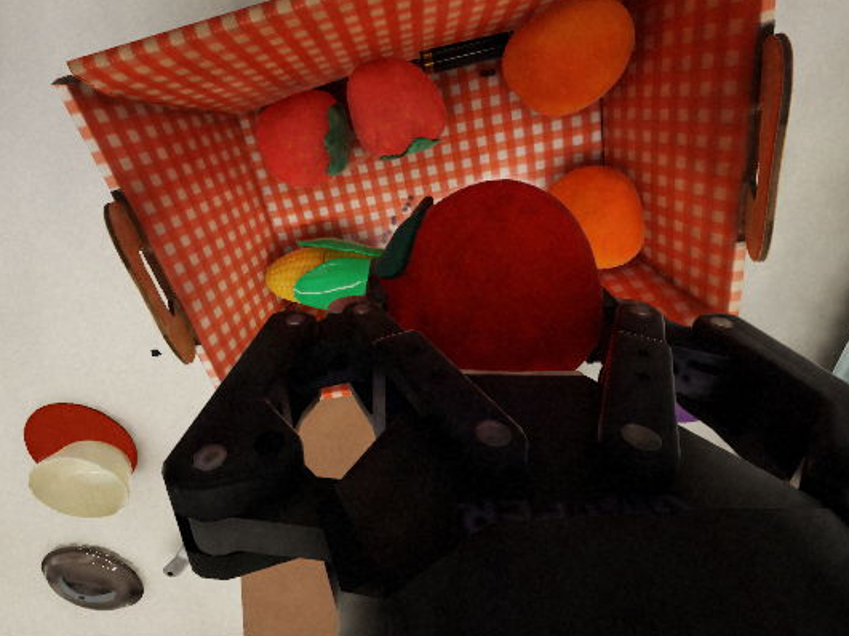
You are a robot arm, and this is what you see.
- the orange fruit at (541, 64) lateral side relative to the gripper: right
- the red fruit at (387, 93) vs the cream bowl at (69, 481) nearest fingers: the red fruit
- the orange fruit at (541, 64) depth along approach from the fingertips: 6cm
- the orange fruit at (541, 64) vertical alignment error from the tool axis, hand camera: 8cm up
